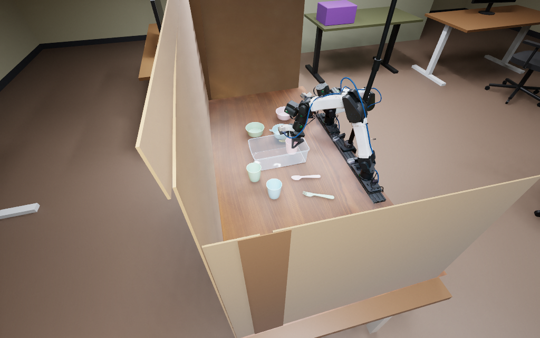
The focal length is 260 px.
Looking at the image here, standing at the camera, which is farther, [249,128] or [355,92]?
[249,128]

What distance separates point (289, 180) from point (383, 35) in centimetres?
78.8

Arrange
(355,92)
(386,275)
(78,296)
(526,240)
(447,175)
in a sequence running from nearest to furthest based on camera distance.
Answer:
(386,275)
(355,92)
(78,296)
(526,240)
(447,175)

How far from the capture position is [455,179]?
2375mm

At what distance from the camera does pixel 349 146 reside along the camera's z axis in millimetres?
1501

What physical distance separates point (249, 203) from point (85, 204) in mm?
1744

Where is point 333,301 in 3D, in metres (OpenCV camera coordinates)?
(0.213, 0.445, 0.870)

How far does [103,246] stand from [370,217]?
206.4 cm

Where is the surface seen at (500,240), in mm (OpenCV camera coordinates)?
(1721, 533, 1936)

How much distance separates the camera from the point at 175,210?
84.86 inches

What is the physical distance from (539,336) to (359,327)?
1.025m

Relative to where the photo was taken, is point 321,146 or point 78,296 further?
point 78,296

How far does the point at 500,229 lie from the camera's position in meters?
2.003

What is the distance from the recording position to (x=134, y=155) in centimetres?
265.5

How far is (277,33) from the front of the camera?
1.772 meters

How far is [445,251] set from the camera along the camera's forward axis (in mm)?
812

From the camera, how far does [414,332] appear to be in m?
1.517
